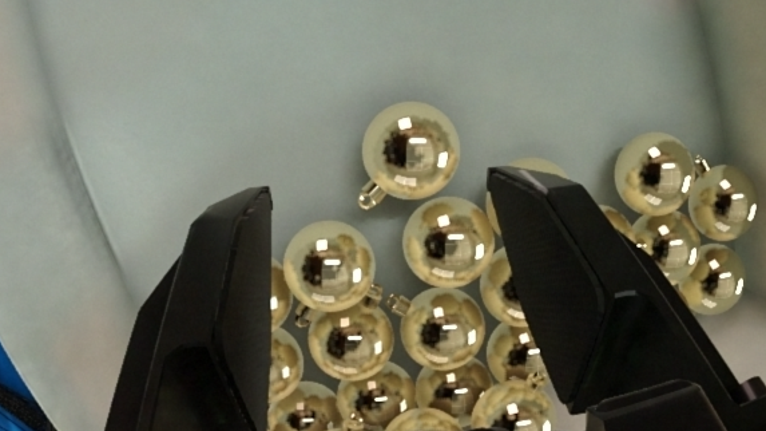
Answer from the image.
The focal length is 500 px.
**Measure the sideways offset of the gold ornament ball @ (x=424, y=143) from the jaws. Report lengths in inches.**
0.6 inches right

**In this wrist-cam shot, is the gold ball @ (x=647, y=157) on the left or the right side of the fingers?
[1] left
[2] right**
[2] right

**Relative to the TCP, is point (x=439, y=133) off to the right?
[1] No
[2] Yes**
[2] Yes

**Would the hand remain short of the gold ornament ball @ (x=424, y=143) following a 0.96 inches forward move along its axis?
[1] Yes
[2] No**
[1] Yes

**if the hand moves 2.4 inches straight ahead, does it still fall short of the gold ball @ (x=647, y=157)
[1] Yes
[2] No**
[2] No

